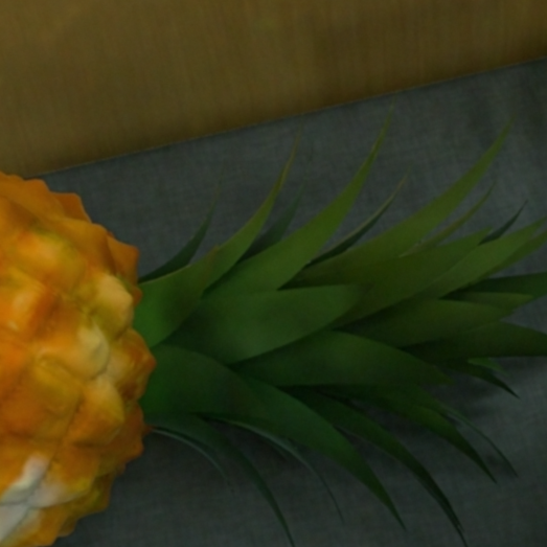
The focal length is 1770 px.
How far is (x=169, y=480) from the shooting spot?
429mm

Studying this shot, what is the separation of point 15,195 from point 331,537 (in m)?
0.111

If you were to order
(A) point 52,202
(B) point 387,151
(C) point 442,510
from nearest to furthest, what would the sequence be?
1. (A) point 52,202
2. (C) point 442,510
3. (B) point 387,151

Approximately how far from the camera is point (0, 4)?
0.430m

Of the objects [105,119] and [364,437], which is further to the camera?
[105,119]

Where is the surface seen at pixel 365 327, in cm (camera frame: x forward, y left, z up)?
(39.2, -2.0, -1.2)

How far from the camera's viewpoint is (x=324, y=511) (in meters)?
0.421

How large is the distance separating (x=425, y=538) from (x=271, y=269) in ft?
0.254

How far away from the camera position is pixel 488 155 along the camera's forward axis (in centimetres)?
38.9

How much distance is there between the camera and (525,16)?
1.555 feet

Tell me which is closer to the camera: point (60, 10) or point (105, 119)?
point (60, 10)

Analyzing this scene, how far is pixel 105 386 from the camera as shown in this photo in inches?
14.62

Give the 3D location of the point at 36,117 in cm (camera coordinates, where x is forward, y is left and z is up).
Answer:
(46.6, 6.2, 4.1)

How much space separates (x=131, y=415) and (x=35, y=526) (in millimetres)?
31

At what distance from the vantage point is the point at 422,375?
14.14 inches

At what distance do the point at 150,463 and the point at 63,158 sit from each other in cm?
9.7

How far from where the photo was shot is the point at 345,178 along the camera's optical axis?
1.536ft
